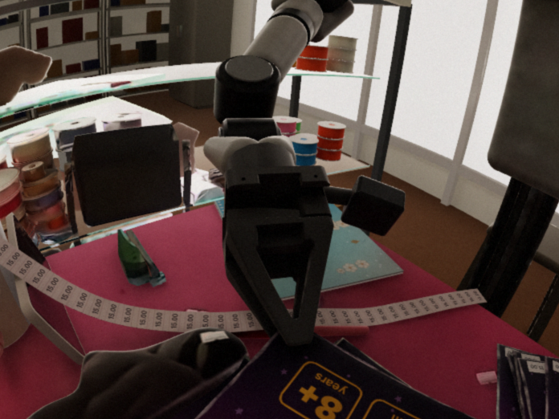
Does the camera see the long white strip @ (x=95, y=307) at a greater distance than the crumpled dark sheet @ (x=166, y=375)? Reply YES or NO.
YES
distance from camera to the point at (x=28, y=272)? Tell me briefly.
About 20.9 cm.
Has the point at (x=501, y=284) got more than 100 cm of space between it and the camera? Reply YES or NO.
NO
Depth ordering question: the point at (x=26, y=52) in front of the point at (x=295, y=382) relative to the camera? Reply YES or NO.
NO
Which of the point at (x=348, y=68) and the point at (x=549, y=359) is at the front, depth-wise? Tell me briefly.
Pretty sure it's the point at (x=549, y=359).
